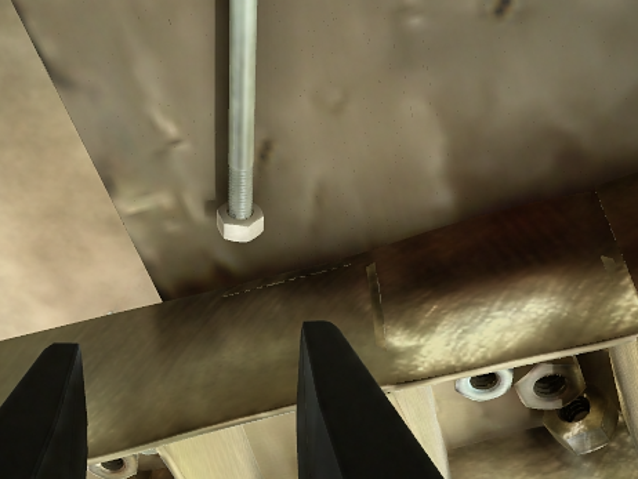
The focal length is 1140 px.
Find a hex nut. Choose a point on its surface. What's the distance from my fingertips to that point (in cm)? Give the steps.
Where the fingertips would meet: pixel (190, 376), depth: about 11.4 cm
Hex nut: pixel (602, 431), depth: about 24.2 cm
Forward = object depth - fingertip depth = 24.2 - 11.4 = 12.8 cm
Right of the fingertips: about 8.5 cm
Down from the fingertips: about 3.7 cm
Distance = sqrt(forward^2 + right^2 + down^2) = sqrt(12.8^2 + 8.5^2 + 3.7^2) = 15.8 cm
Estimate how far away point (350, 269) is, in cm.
23.3
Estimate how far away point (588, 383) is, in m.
0.250
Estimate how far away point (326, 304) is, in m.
0.228
